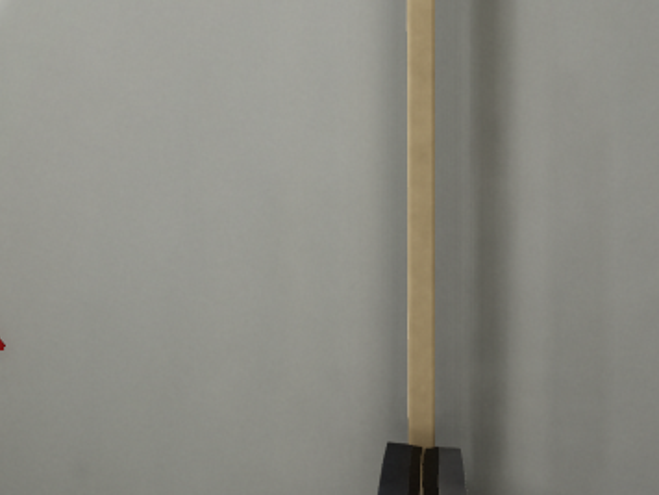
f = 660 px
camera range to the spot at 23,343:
16.1 cm
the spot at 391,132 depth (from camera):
12.4 cm
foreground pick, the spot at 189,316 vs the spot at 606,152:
the spot at 606,152
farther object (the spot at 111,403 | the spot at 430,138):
the spot at 111,403
